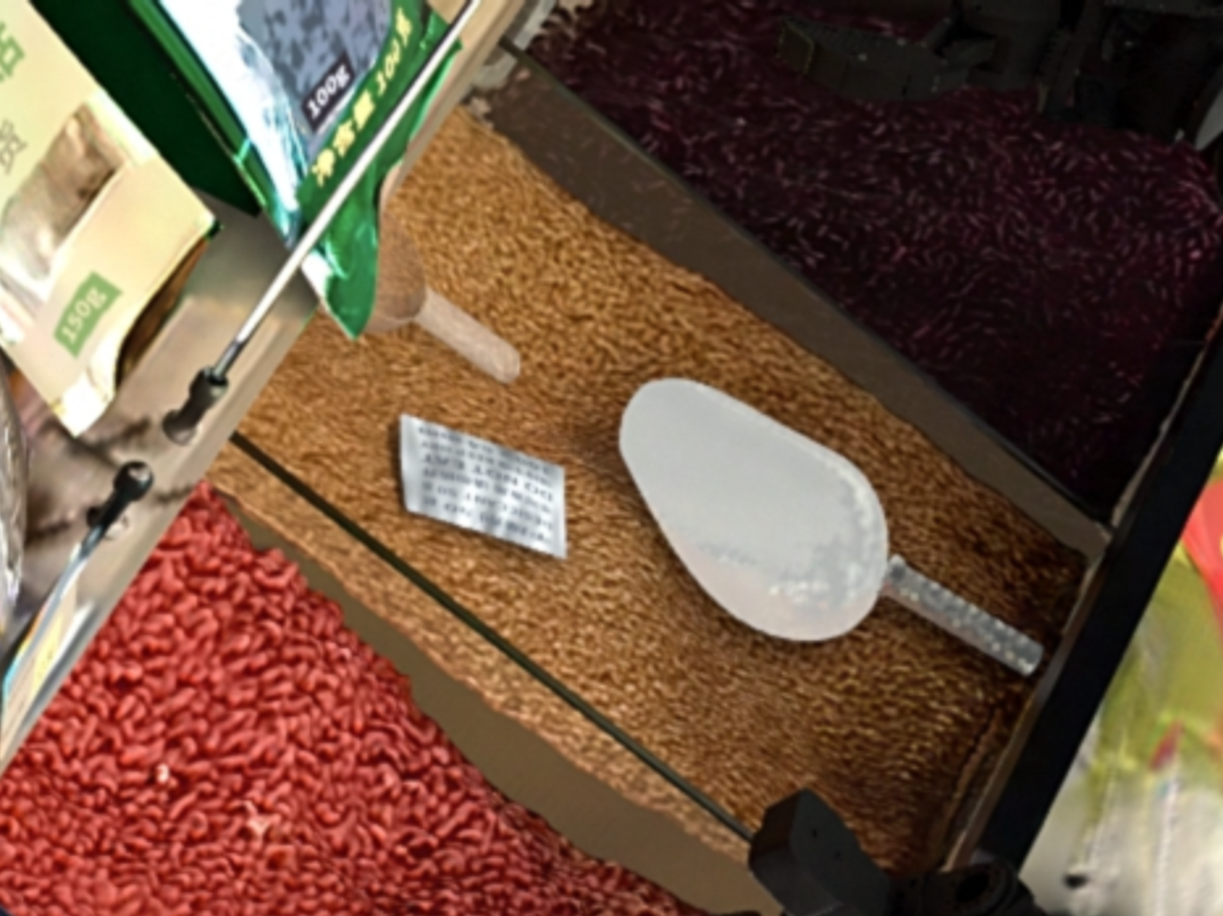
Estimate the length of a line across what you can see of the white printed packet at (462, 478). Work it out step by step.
Physical span ≈ 9.8 cm
Edges: (402, 460), (563, 510)
Apparent span = √((563 − 402)² + (510 − 460)²) = 169 px
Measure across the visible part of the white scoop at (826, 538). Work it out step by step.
Physical span ≈ 10.8 cm
Edges: (746, 621), (873, 491)
Apparent span = √((873 − 746)² + (621 − 491)²) = 182 px
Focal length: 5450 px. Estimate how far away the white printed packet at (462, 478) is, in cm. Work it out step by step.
Depth = focal length × physical span ÷ apparent span = 5450 × 9.8 ÷ 169 = 316.0 cm
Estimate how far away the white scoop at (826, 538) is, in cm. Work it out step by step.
Depth = focal length × physical span ÷ apparent span = 5450 × 10.8 ÷ 182 = 323.4 cm
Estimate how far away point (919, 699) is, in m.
3.092
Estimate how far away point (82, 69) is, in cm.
229.1
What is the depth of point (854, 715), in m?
3.085
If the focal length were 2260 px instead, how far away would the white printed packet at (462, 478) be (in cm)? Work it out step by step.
Depth = focal length × physical span ÷ apparent span = 2260 × 9.8 ÷ 169 = 131.1 cm
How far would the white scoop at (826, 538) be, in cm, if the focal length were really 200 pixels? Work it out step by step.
Depth = focal length × physical span ÷ apparent span = 200 × 10.8 ÷ 182 = 11.9 cm
